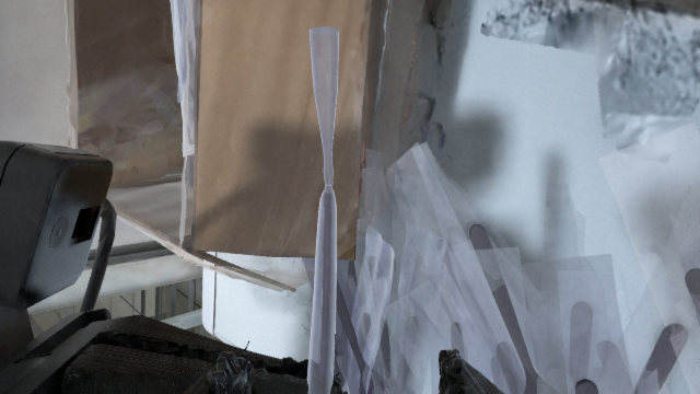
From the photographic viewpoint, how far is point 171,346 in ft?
0.540

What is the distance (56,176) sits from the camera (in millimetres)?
124

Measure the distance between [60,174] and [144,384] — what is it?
61 mm

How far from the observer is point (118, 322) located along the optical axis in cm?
17.2

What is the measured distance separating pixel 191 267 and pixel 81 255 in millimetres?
451

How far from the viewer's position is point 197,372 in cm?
14.7

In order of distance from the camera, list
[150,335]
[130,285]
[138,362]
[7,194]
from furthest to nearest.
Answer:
[130,285] > [150,335] > [138,362] > [7,194]

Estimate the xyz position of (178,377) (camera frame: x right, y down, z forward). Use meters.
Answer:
(-0.049, 0.052, 0.143)

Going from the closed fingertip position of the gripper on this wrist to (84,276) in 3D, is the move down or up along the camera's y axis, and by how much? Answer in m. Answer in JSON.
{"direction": "down", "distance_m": 0.044}

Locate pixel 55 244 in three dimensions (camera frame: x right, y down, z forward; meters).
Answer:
(-0.080, 0.013, 0.135)

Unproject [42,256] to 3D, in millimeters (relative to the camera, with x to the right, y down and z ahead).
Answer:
(-80, 15, 129)

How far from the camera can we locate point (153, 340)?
0.536 feet

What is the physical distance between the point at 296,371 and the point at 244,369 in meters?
0.082

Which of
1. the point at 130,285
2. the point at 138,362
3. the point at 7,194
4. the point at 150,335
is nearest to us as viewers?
the point at 7,194

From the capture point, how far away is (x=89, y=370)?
0.438ft

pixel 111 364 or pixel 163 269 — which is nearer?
pixel 111 364

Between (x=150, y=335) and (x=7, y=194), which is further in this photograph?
(x=150, y=335)

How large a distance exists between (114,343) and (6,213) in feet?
0.195

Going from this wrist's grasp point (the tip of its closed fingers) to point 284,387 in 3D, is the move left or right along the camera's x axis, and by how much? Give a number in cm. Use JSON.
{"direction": "left", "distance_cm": 1.9}

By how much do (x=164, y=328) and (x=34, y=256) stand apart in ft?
0.195

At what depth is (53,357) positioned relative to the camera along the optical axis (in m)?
0.145

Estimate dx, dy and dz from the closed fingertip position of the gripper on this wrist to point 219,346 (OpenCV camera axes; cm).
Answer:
(-4.3, 1.5, 7.4)

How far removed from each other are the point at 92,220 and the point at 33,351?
0.045 m

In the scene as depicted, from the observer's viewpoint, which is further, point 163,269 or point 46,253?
point 163,269

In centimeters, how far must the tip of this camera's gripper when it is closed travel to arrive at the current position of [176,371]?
7.0

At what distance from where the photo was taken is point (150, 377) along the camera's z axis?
13.9cm

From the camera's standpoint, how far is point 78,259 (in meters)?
0.155
